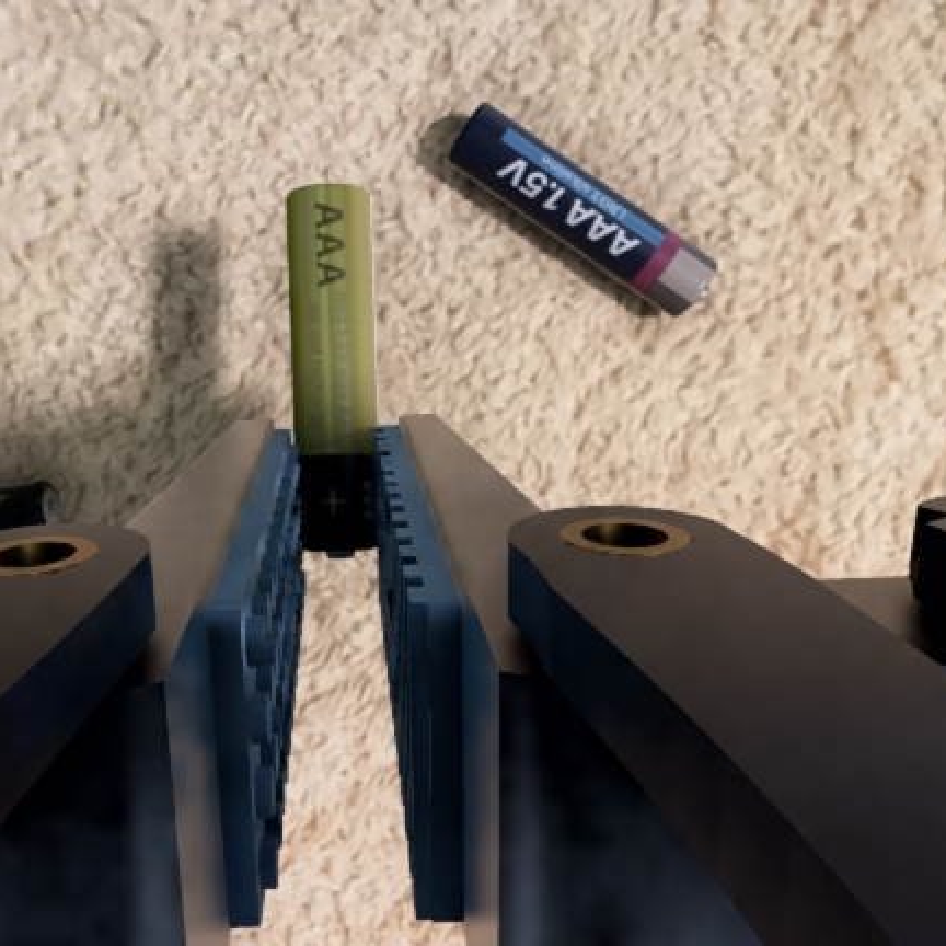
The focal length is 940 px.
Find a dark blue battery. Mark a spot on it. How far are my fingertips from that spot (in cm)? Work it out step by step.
Where the fingertips would meet: at (339, 519), depth ≈ 11.2 cm
Dark blue battery: at (636, 261), depth ≈ 13.9 cm
Forward = object depth - fingertip depth = 13.9 - 11.2 = 2.7 cm
Right of the fingertips ≈ 4.4 cm
Down from the fingertips ≈ -3.7 cm
Straight-line distance = √(forward² + right² + down²) = √(2.7² + 4.4² + (-3.7)²) = 6.4 cm
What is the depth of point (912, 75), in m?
0.144
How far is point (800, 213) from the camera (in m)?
0.147
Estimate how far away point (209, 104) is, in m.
0.151
